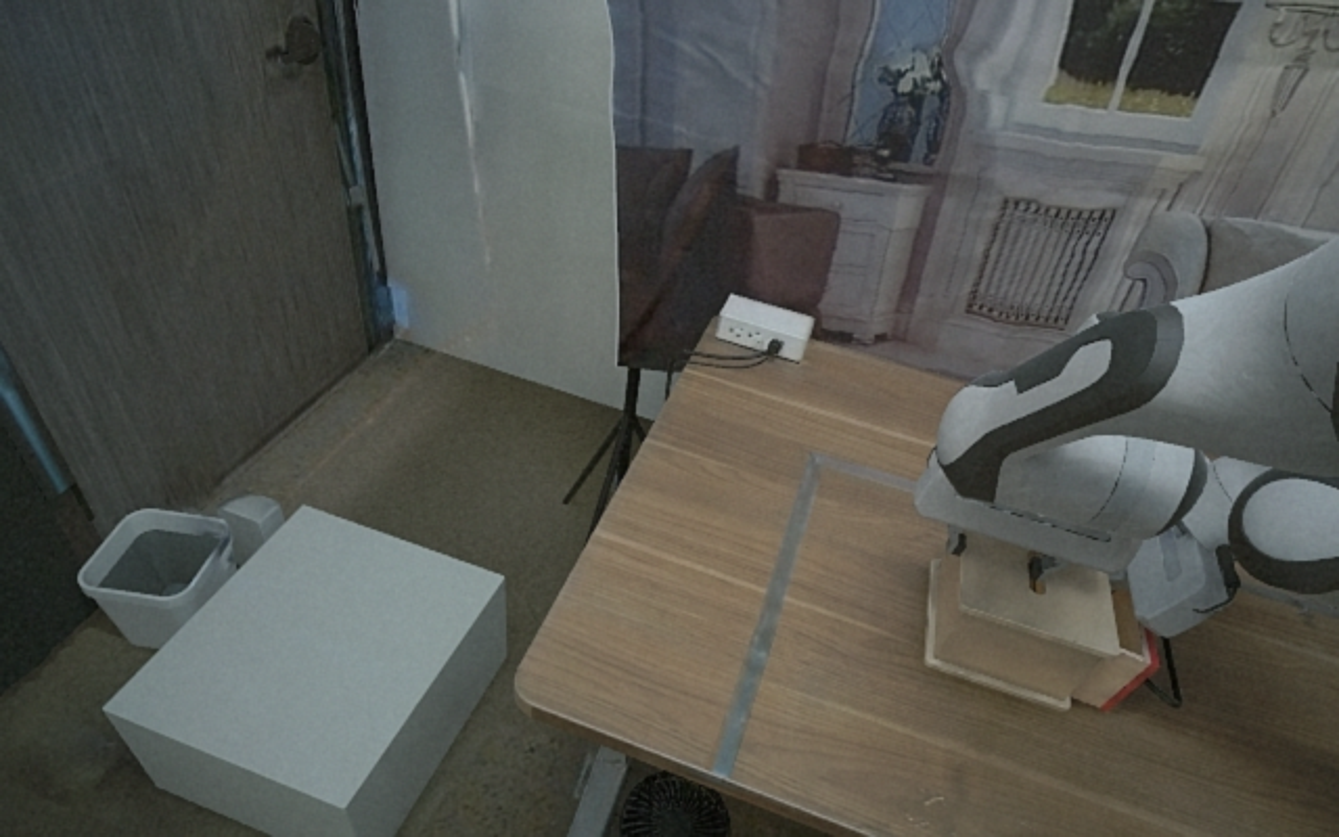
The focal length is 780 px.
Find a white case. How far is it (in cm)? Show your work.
Pixel: (350, 637)
Endpoints: (205, 602), (445, 753)
Size in the image = √((445 - 205)² + (753 - 602)²) = 284 px
Actual size ≈ 52.3 cm
Distance from the camera = focal length · actual size / size in the image = 780 · 52.3 / 284 = 143.6 cm
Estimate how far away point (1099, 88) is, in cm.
91.1
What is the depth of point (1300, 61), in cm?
84.8
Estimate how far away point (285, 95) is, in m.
1.767
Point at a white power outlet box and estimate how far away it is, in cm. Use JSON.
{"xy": [770, 325], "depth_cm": 118.7}
